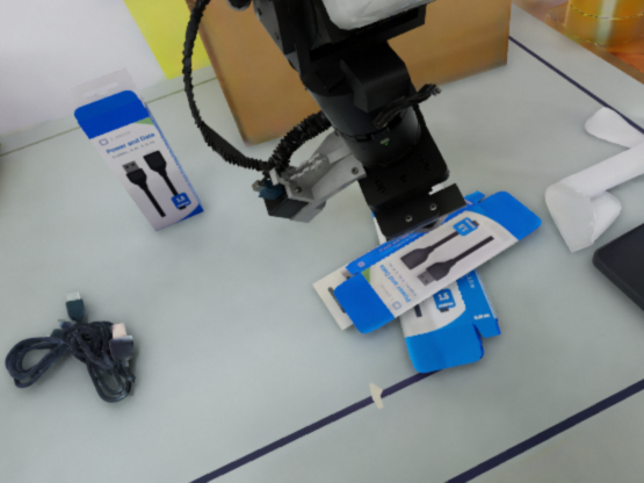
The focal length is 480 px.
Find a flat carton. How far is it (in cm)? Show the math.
Position in the image: (448, 334)
Edge pixels: (406, 343), (490, 308)
Size in pixels = √((490 - 406)² + (343 - 308)²) = 91 px
Real size ≈ 8.5 cm
Distance = focal length · real size / size in pixels = 480 · 8.5 / 91 = 44.8 cm
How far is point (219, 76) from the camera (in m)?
0.590
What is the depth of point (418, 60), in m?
0.652
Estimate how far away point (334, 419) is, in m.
0.408
